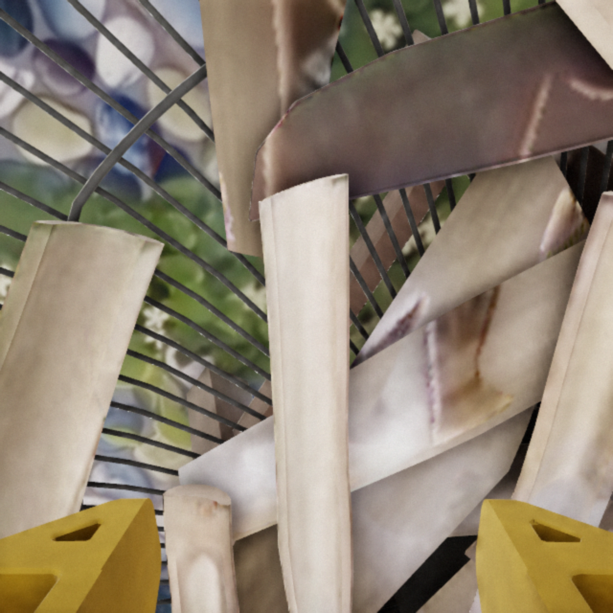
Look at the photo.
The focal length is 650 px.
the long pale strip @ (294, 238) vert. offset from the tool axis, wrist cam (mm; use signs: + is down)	-14
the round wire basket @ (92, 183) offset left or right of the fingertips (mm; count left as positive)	+55
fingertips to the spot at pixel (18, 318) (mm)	93
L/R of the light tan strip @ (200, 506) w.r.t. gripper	left
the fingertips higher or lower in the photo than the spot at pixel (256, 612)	higher
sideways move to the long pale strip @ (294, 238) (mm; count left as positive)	+6
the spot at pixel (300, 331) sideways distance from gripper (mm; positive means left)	+5
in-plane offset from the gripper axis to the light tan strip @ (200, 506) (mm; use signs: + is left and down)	(+31, +56)
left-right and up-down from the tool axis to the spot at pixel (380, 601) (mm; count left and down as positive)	(-19, +99)
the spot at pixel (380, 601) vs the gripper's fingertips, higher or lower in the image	lower
